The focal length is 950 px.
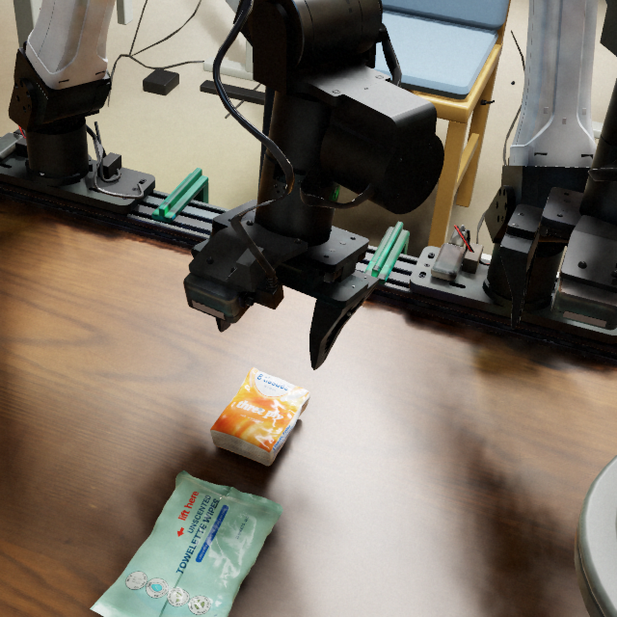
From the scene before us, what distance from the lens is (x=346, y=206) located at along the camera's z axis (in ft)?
1.964

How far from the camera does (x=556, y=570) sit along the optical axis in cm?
69.1

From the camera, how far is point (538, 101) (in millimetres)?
786

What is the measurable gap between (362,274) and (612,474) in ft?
1.166

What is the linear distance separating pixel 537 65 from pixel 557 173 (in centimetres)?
9.1

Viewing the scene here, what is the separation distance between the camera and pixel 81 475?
73.2 centimetres

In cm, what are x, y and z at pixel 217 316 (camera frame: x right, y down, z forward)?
(-6.2, 0.6, 64.1)

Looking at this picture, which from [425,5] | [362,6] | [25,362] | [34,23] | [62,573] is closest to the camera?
[362,6]

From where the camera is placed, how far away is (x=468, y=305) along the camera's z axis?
0.891 m

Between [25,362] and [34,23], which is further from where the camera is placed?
[34,23]

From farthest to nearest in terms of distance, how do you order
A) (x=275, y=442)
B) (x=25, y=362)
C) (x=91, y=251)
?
(x=91, y=251) → (x=25, y=362) → (x=275, y=442)

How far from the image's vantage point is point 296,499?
0.727 metres

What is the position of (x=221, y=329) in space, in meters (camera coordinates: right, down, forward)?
(-0.069, 0.016, 0.747)

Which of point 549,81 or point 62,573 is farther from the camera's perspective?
point 549,81

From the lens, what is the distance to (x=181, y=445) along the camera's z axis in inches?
30.06

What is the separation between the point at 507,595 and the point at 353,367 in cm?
25.5

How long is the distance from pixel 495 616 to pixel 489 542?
64 mm

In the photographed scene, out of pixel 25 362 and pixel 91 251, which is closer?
pixel 25 362

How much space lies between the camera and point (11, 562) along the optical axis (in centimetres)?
66.6

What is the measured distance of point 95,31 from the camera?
858 millimetres

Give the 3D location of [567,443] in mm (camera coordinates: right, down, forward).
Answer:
(217, 113, 793)

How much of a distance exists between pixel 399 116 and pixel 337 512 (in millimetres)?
310

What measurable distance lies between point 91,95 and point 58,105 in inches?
1.42
